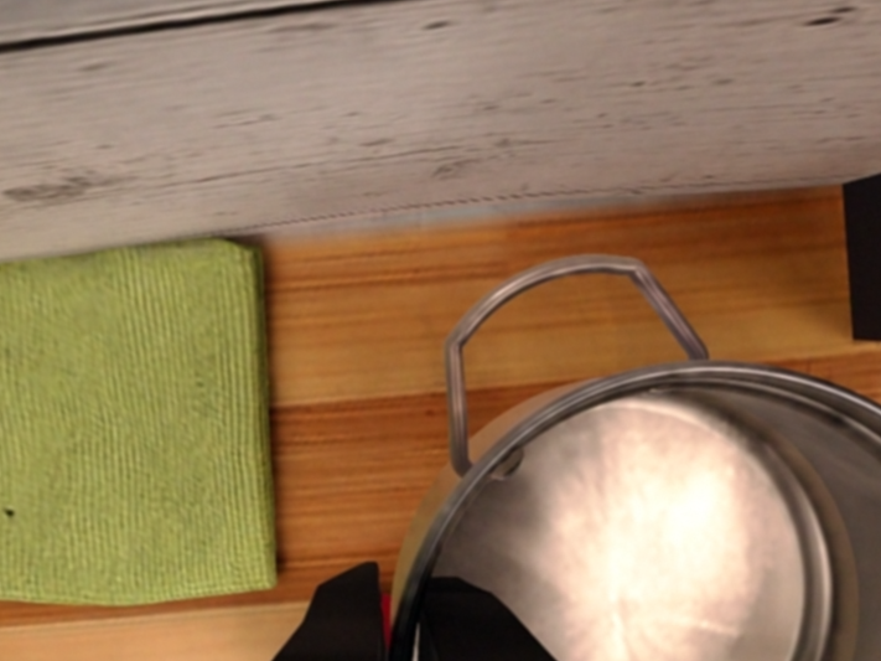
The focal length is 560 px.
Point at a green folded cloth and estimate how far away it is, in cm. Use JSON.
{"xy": [94, 368], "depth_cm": 16.2}
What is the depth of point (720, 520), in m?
0.110
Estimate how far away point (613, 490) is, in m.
0.108
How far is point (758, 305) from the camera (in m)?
0.168
